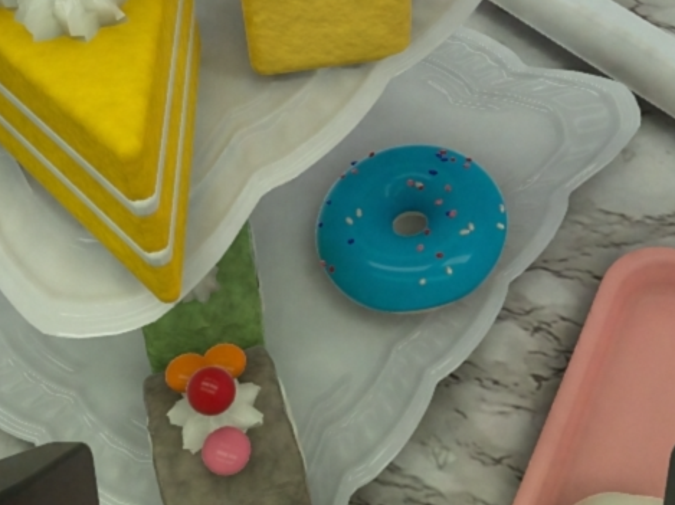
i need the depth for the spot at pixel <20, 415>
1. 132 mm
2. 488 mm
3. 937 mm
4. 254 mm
4. 254 mm
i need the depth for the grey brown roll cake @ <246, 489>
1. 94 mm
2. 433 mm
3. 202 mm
3. 202 mm
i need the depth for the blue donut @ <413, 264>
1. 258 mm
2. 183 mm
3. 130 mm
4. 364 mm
1. 258 mm
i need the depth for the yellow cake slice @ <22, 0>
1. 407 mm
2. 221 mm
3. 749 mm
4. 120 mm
4. 120 mm
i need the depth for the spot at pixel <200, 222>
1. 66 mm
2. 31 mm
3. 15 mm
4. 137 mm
4. 137 mm
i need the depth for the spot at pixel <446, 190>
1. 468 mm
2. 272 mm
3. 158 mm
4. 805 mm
2. 272 mm
